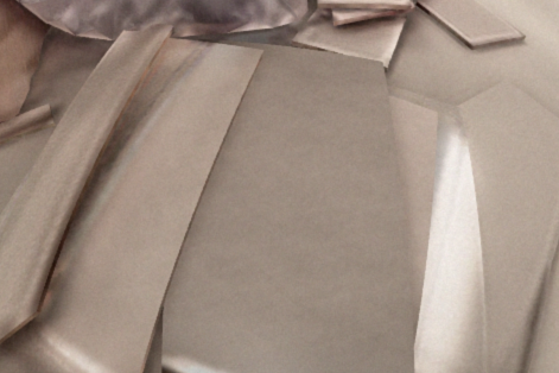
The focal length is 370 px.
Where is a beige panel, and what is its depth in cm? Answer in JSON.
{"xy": [325, 313], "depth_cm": 11.9}
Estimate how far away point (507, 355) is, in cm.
11.7
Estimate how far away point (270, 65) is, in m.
0.182
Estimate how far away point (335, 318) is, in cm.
11.8
